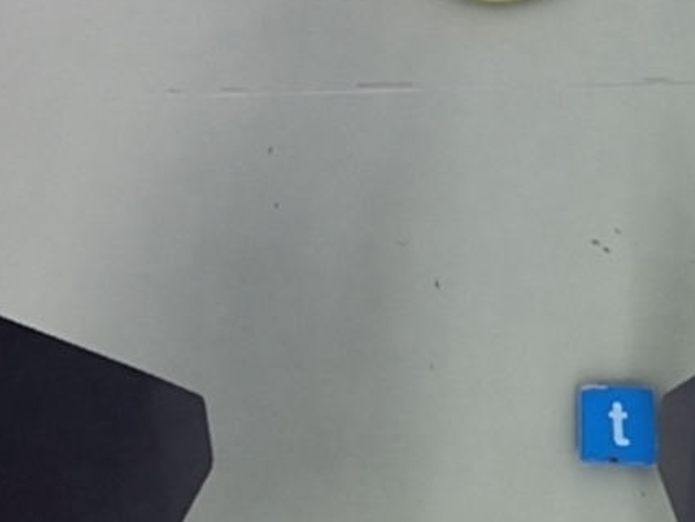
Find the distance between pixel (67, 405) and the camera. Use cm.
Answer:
around 7.1cm
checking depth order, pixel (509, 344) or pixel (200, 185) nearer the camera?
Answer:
pixel (509, 344)
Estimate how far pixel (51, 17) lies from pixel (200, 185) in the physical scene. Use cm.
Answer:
around 16.8cm
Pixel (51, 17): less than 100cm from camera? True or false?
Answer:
true
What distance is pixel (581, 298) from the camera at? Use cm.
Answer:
around 31.9cm
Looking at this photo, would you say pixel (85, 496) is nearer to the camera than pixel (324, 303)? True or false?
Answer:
true
